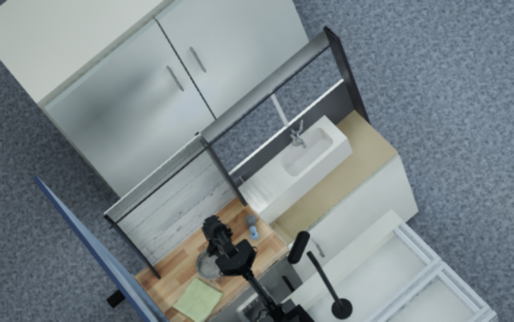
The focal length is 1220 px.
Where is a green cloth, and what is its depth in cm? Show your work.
Position in the image: (198, 300)
Edges: (187, 316), (208, 284)
Size in pixels = √((208 − 187)² + (316 − 284)²) = 38 px
Actual size ≈ 10.8 cm
Depth = focal length × actual size / size in pixels = 1220 × 10.8 / 38 = 346.7 cm
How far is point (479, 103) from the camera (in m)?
4.152
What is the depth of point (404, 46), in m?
4.326
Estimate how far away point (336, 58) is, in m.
3.463
